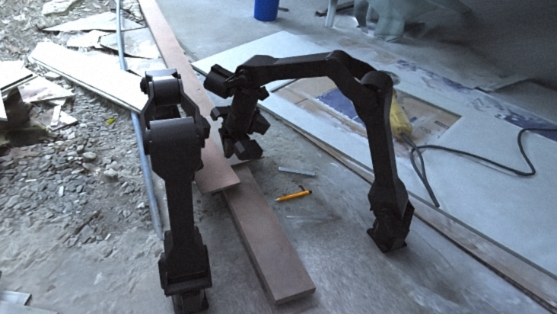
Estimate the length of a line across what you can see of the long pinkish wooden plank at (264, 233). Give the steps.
Actual span ≈ 9.1 cm
Endpoints: (245, 243), (281, 225)
Span in pixels = √((281 − 245)² + (243 − 225)²) = 40 px
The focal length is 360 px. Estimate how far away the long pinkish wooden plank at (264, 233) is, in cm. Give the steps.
Depth = focal length × actual span ÷ span in pixels = 360 × 9.1 ÷ 40 = 81.9 cm
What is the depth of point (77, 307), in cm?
68.9
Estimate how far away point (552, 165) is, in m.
1.018
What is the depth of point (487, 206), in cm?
89.1
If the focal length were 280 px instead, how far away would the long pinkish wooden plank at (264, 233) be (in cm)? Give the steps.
Depth = focal length × actual span ÷ span in pixels = 280 × 9.1 ÷ 40 = 63.7 cm
